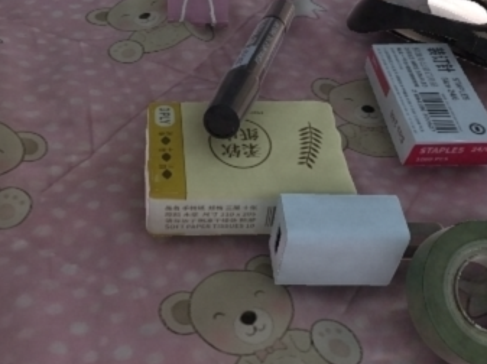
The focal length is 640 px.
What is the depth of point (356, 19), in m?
0.330
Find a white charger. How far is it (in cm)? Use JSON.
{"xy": [353, 224], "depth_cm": 21.2}
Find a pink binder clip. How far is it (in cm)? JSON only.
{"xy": [192, 6], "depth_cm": 33.5}
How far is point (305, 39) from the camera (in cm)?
33.4
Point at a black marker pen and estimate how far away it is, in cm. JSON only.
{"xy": [266, 51], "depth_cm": 27.6}
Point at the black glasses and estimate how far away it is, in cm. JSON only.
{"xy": [408, 22], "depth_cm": 30.8}
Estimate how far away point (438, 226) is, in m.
0.223
